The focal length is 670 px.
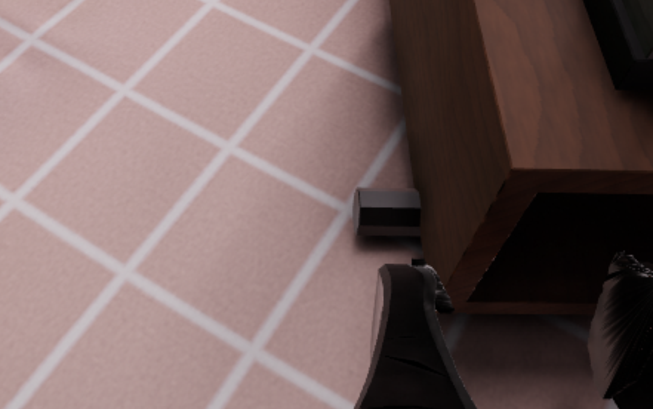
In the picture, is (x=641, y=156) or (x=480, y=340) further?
(x=480, y=340)

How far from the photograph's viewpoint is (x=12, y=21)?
0.216 meters

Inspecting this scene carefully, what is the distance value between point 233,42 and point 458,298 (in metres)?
0.115

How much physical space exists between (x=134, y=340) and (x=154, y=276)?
0.058ft

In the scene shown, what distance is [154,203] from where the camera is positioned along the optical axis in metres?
0.184

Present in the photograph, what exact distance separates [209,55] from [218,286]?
3.24 inches

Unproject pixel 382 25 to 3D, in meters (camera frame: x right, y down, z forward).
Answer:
(0.019, -0.060, 0.230)

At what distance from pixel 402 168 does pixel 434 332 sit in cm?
10.9

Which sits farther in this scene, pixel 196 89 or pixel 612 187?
pixel 196 89

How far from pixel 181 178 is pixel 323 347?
6.3cm

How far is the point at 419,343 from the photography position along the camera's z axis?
9.0 centimetres

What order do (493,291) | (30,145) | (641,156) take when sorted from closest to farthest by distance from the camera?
(641,156)
(493,291)
(30,145)

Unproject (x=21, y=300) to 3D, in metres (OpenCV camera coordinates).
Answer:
(-0.077, 0.024, 0.165)

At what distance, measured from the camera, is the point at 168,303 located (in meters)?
0.169

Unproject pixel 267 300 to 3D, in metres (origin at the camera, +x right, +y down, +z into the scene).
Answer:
(-0.015, 0.024, 0.172)

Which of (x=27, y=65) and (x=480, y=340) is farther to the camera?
(x=27, y=65)

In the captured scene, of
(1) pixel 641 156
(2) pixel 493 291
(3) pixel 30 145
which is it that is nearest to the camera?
(1) pixel 641 156

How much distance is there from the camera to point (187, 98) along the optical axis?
0.205 meters

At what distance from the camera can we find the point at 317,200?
19.0cm

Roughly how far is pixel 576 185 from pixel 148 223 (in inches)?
4.33

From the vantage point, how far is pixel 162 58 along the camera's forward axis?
0.213 m

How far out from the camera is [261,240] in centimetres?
18.1

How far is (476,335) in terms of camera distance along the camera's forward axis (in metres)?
0.173
